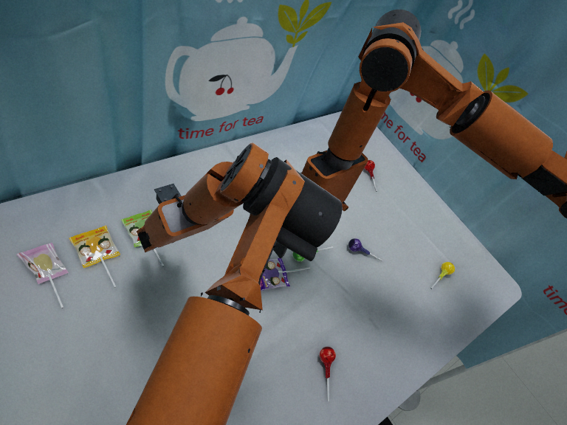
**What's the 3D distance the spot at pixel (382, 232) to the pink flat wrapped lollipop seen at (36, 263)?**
62.7 cm

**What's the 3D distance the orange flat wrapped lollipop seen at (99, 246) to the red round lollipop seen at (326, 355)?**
40.0 cm

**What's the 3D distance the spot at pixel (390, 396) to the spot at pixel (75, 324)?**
49.6 cm

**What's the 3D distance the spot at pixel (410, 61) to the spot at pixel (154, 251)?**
48.6 cm

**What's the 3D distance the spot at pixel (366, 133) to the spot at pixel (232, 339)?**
28.5 cm

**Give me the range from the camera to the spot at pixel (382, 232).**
85.1 cm

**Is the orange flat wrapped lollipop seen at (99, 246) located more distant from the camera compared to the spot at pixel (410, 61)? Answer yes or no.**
yes

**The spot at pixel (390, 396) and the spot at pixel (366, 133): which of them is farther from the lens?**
the spot at pixel (390, 396)

